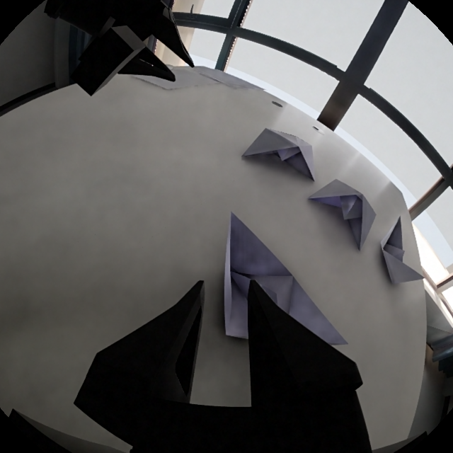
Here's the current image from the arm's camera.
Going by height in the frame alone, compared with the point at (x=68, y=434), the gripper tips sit higher.
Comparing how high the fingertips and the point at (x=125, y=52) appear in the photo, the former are lower.
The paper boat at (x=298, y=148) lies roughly 13.3 inches from the fingertips.
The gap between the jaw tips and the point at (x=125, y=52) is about 5.8 inches.
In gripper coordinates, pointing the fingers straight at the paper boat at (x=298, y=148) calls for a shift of 5.2 inches to the right and 2.5 inches up.
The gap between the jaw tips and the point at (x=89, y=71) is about 6.2 inches.
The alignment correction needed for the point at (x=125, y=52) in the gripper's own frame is 2.2 inches to the left and 5.4 inches up.
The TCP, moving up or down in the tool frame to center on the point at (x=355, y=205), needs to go 0.8 inches down.
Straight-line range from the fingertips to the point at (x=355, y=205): 12.4 inches.
